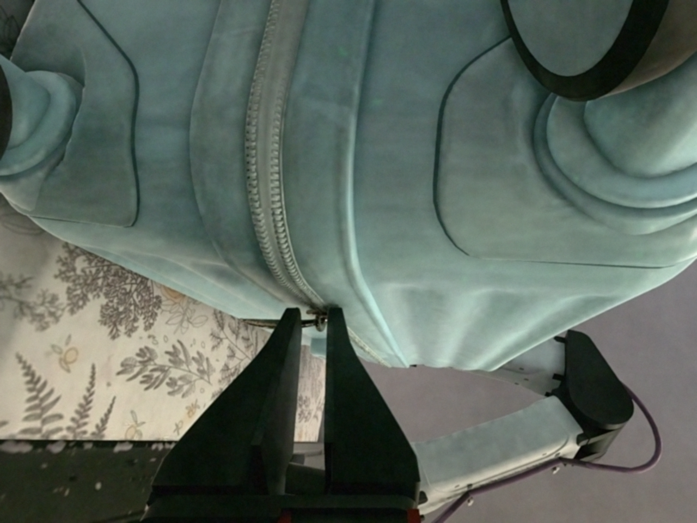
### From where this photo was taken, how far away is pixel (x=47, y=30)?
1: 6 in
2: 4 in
1

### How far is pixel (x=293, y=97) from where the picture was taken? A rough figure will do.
4 in

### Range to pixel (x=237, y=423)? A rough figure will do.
4 in

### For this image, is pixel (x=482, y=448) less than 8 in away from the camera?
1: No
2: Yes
1

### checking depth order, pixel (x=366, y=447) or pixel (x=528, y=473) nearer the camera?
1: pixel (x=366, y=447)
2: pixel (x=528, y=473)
1

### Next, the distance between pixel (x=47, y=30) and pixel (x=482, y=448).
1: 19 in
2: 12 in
1

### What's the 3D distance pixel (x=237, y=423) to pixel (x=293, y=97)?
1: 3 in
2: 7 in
1

